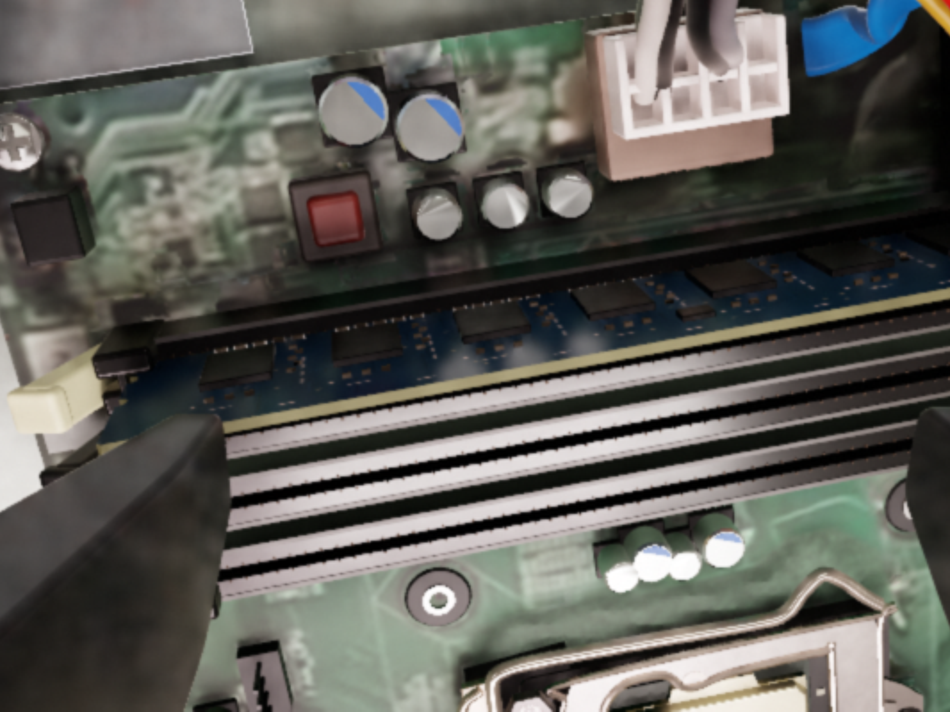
If you want to line up with the installed ram module, is it a left or a right move? Use a full sentence.
With respect to the fingers, the installed ram module is located on the right.
In the wrist image, what vertical offset does the point at (496, 109) have from the end effector's pointing axis? In centimeters, please. No need to be exact. Use a full sentence.
In the gripper frame, the vertical correction needed to align with the point at (496, 109) is 2 cm up.
Could you estimate how far the point at (442, 445) is from the fingertips of the gripper? In centimeters, please. No need to be exact. Use a full sentence.
From the fingertips, the distance to the point at (442, 445) comes to 4 cm.
Please find the distance between the point at (760, 282) and the gripper's fingertips. In centimeters, please. No need to be exact. Use a full sentence.
Measured from the fingertips, the point at (760, 282) is 4 cm away.
How far ahead, along the approach direction, is the installed ram module from the gripper fingers? In centimeters, please. No need to be exact. Use a full sentence.
Along where the gripper points, the separation between its tips and the installed ram module is 3 cm.
How far past the fingertips, in the pointing direction, is the point at (496, 109)? In centimeters, please. No need to be exact. Use a full sentence.
The approach depth from the fingertips to the point at (496, 109) is about 5 cm.
